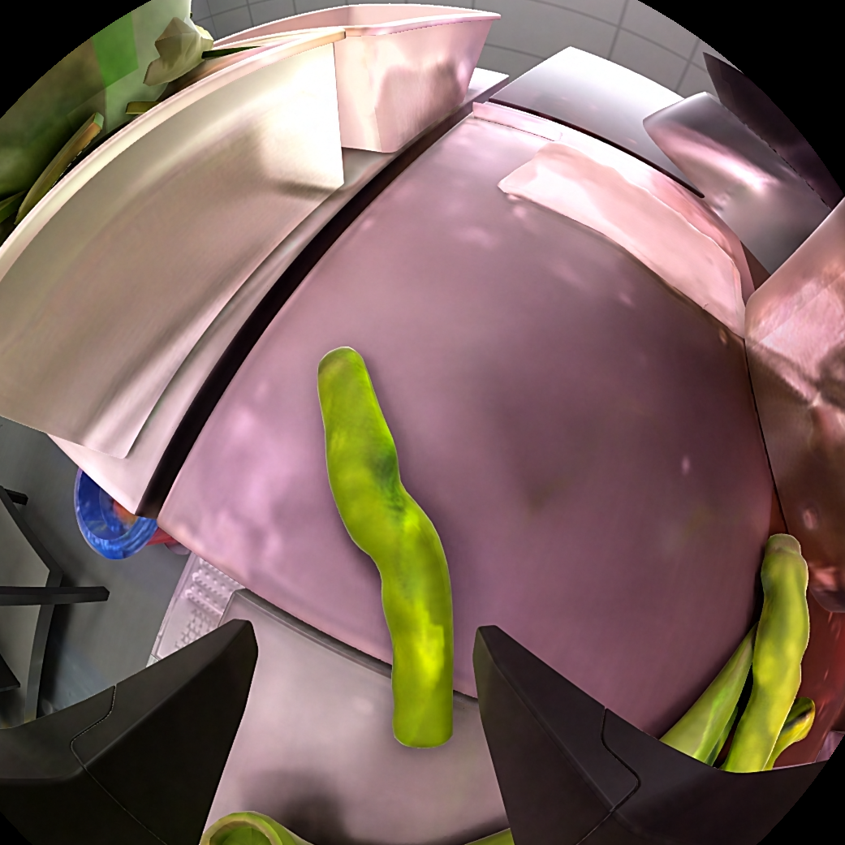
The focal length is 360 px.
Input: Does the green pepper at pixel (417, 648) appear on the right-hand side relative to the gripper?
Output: yep
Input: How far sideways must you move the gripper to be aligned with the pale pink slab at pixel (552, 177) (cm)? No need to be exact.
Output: Probably 12 cm right.
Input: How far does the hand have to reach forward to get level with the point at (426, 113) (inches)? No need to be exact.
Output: Approximately 8 in.
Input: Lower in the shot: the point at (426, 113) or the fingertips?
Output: In the shot, the fingertips appear lower than the point at (426, 113).
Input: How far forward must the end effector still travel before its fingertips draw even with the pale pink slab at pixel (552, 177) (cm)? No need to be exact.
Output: That'd be 17 cm.
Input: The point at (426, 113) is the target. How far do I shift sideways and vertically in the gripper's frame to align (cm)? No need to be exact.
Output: To center the point at (426, 113) on the tool axis, the gripper moves 3 cm right and 30 cm up.
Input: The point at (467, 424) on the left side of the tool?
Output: nope
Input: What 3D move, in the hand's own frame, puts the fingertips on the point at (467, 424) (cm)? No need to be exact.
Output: It's 4 cm right, 4 cm up and 8 cm forward in the gripper's frame.
